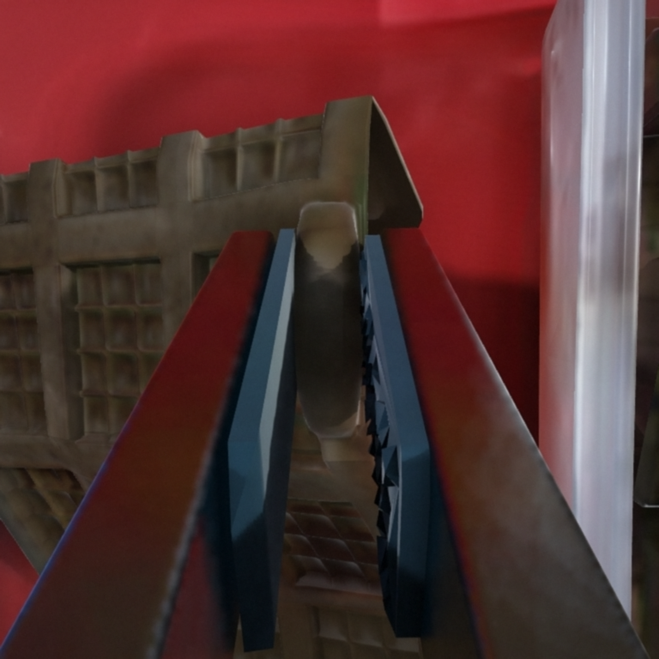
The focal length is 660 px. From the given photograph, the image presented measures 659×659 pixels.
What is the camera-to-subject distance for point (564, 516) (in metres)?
0.038

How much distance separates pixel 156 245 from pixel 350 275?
0.162 feet

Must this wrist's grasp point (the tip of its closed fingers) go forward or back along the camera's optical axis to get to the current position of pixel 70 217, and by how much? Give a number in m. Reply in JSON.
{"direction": "forward", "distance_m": 0.035}

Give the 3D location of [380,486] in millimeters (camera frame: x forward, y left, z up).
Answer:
(64, -5, -15)

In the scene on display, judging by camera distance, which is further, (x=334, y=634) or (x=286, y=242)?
(x=334, y=634)

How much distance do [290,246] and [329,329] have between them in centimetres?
1.2

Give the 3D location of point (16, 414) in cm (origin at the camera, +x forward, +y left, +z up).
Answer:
(14.8, 7.0, -1.9)

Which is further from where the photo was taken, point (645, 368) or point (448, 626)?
point (645, 368)

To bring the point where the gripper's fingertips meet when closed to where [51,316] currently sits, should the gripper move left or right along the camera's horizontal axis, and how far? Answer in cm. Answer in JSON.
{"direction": "left", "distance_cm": 5.7}

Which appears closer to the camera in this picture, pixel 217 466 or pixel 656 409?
pixel 217 466

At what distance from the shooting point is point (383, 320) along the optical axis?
0.213 ft

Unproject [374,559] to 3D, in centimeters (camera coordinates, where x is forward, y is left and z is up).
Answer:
(13.5, -0.9, -4.7)

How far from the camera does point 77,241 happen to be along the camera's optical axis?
131 millimetres

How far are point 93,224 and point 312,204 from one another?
0.177 ft

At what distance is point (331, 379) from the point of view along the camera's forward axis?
0.087 m

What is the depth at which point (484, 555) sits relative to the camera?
3.5 cm

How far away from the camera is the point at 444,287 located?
0.071m

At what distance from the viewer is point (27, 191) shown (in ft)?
0.445

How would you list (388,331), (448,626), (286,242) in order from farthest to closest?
(286,242) > (388,331) > (448,626)

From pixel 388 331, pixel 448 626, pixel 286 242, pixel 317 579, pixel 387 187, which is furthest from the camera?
pixel 317 579

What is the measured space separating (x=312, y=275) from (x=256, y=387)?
3.6 centimetres

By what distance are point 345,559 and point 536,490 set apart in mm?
105

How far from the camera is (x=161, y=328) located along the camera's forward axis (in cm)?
12.7

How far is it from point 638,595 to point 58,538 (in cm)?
13.6

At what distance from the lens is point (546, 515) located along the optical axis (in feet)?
0.125

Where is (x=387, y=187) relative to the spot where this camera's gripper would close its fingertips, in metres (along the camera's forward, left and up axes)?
(0.028, -0.011, 0.022)

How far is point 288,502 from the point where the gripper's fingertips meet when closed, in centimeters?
5.0
